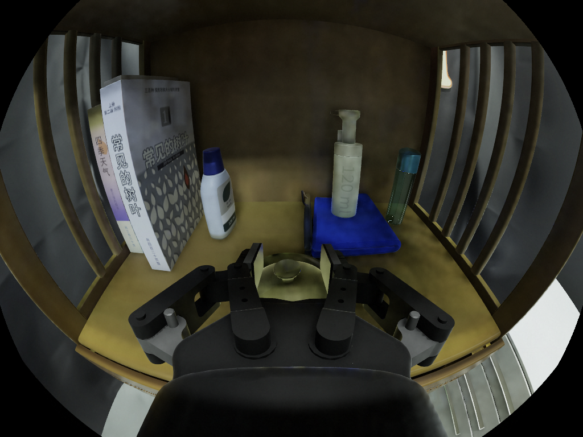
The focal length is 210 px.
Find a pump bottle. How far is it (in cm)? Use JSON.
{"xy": [341, 207], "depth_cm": 34.6}
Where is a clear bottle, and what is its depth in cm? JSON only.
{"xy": [400, 198], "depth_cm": 32.7}
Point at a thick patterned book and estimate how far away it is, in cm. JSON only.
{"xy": [150, 132], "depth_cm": 19.3}
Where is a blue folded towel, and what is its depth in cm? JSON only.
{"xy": [376, 239], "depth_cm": 28.3}
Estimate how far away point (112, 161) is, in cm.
16.5
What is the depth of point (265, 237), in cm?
32.6
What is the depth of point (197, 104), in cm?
31.6
